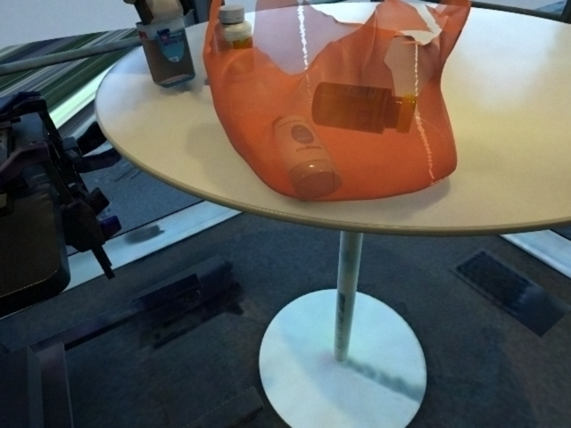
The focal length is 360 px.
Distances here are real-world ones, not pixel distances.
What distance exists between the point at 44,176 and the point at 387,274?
1.387m

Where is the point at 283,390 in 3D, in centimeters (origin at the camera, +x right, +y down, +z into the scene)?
(-0.8, 60.1, 123.5)

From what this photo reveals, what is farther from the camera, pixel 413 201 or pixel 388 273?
pixel 388 273

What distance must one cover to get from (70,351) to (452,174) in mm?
1557

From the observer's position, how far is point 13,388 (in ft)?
3.512

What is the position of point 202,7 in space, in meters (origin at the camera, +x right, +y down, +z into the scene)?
(-0.325, -0.813, 1.425)

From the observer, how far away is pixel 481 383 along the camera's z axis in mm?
1224

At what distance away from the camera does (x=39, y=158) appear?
453mm

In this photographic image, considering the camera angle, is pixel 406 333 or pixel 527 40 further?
pixel 406 333

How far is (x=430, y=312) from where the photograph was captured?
144.2cm

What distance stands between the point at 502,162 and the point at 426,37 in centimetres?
45.1

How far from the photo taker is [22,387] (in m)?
1.071

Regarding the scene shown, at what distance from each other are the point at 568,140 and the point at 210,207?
177.9cm

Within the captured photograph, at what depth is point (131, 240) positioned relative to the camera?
1.848 meters

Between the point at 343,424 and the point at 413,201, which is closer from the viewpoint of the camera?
the point at 413,201

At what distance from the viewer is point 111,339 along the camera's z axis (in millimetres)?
1435

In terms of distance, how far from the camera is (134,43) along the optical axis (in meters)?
1.331

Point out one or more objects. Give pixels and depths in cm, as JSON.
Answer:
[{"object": "orange plastic bag", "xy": [326, 154], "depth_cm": 28.3}]
